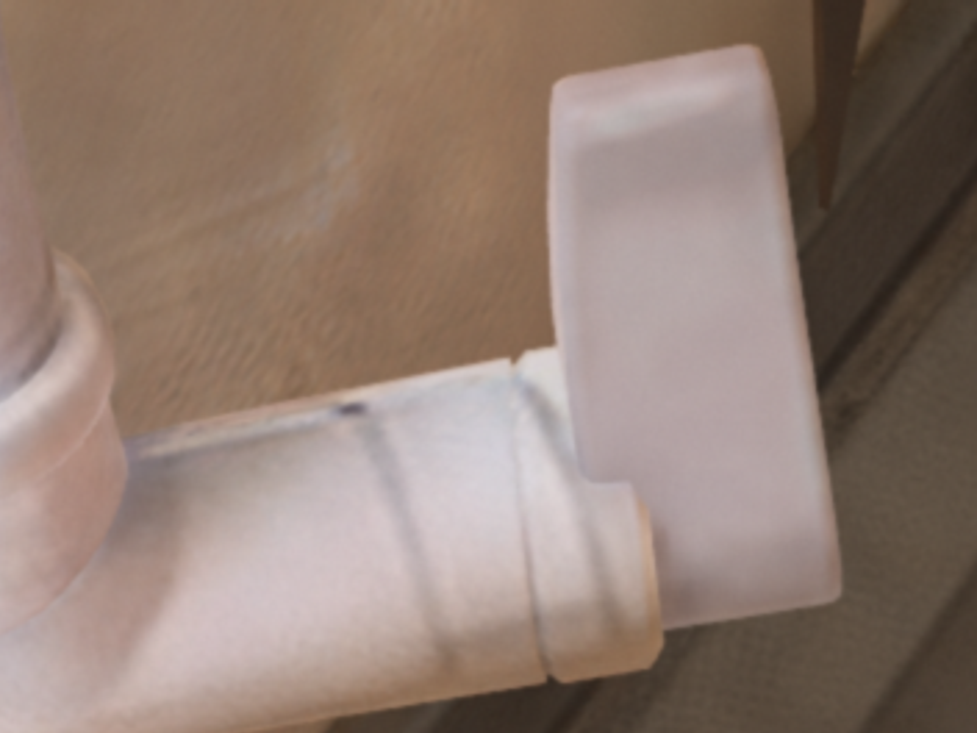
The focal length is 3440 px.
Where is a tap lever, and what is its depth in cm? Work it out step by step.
Location: (739, 412)
Edges: (558, 357), (807, 322)
Apparent span = √((807 − 558)² + (357 − 322)²) = 251 px
True span ≈ 2.0 cm
Depth = focal length × true span ÷ apparent span = 3440 × 2.0 ÷ 251 = 27.4 cm
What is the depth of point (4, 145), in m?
0.255
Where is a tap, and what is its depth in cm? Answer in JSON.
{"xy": [167, 601], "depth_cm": 28.9}
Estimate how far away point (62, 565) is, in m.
0.287
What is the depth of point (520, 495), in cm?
28.8
